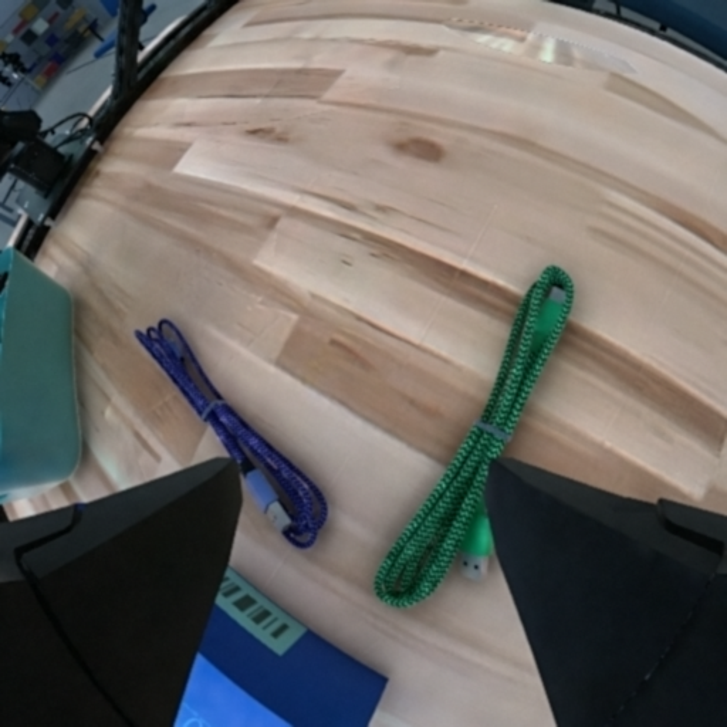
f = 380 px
Is distance camera to the spot at column 463, row 85 smaller than 30 cm? (yes/no)
Yes
What depth does the camera see the spot at column 618, row 438 at? Answer in a sentence.
That's 14.1 cm.
So is the spot at column 513, row 195 further from the camera than 10 cm, would you say? (yes/no)
Yes
